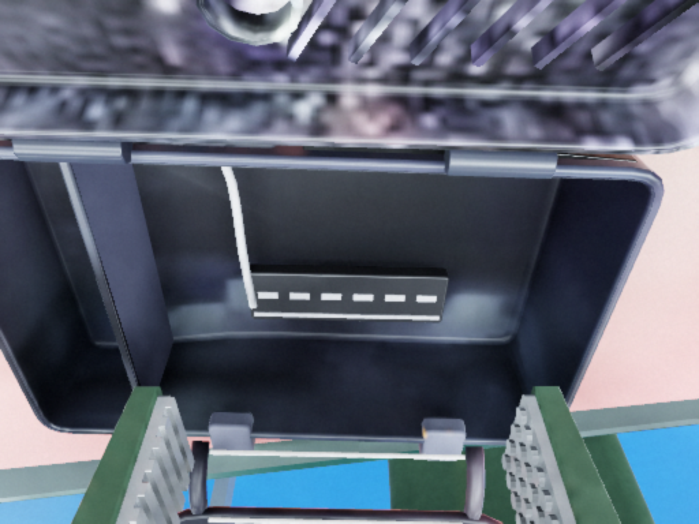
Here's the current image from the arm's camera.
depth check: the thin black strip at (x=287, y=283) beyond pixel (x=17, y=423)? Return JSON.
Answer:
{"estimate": false}
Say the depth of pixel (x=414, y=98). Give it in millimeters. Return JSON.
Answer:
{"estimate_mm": 83}
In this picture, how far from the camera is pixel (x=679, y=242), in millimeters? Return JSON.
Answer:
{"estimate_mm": 144}
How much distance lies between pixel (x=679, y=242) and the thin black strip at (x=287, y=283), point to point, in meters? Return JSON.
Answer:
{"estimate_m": 0.102}
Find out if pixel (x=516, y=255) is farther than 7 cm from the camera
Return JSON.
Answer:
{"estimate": true}
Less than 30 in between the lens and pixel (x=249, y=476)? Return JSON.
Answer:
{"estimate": false}
